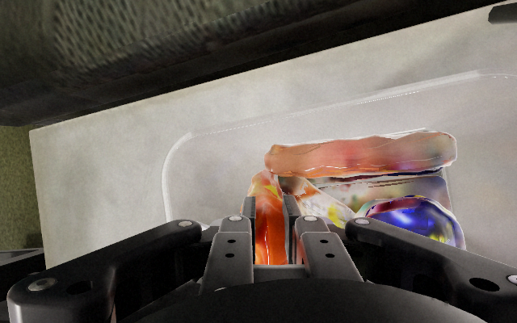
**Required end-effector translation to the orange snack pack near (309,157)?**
27 mm right, 26 mm up, 36 mm forward

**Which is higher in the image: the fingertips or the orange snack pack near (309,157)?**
the orange snack pack near (309,157)

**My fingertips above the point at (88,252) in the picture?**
yes

